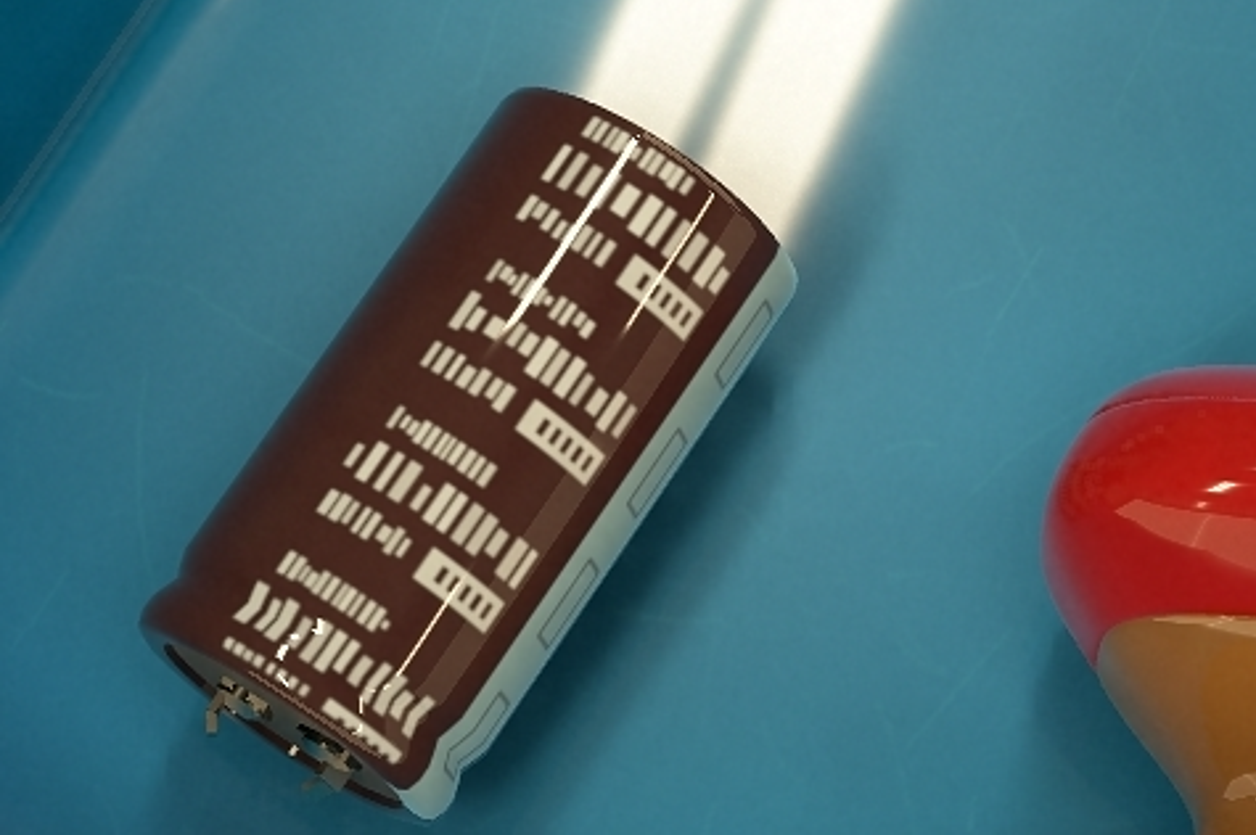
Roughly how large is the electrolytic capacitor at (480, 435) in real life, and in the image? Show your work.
Actual span ≈ 6.6 cm
Edge pixels: (270, 746), (675, 148)
Apparent span = √((675 - 270)² + (746 - 148)²) = 722 px
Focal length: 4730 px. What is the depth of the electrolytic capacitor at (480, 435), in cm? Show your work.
Distance = focal length × actual span / apparent span = 4730 × 6.6 / 722 = 43.2 cm
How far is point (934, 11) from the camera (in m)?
0.46
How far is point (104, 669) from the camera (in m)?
0.44
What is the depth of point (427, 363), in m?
0.41
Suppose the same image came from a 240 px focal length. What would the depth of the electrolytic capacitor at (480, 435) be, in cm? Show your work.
Distance = focal length × actual span / apparent span = 240 × 6.6 / 722 = 2.2 cm
